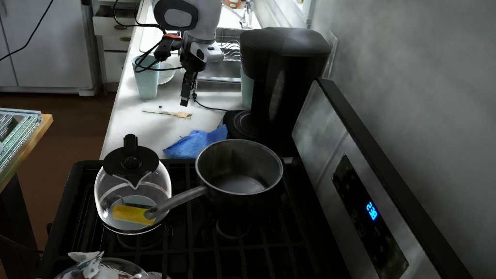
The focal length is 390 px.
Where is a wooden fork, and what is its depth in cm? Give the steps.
Position in the image: (180, 115)
Opposite edges: (141, 110), (189, 115)
Apparent size = √((189 − 141)² + (115 − 110)²) = 48 px
Actual size ≈ 15.2 cm
Depth = focal length × actual size ÷ apparent size = 390 × 15.2 ÷ 48 = 123.5 cm
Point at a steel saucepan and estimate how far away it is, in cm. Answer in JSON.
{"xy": [234, 170], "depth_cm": 97.5}
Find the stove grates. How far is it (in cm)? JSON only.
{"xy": [302, 230], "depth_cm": 85.1}
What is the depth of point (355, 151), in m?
0.71
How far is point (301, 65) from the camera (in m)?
0.96
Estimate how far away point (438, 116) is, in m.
0.68
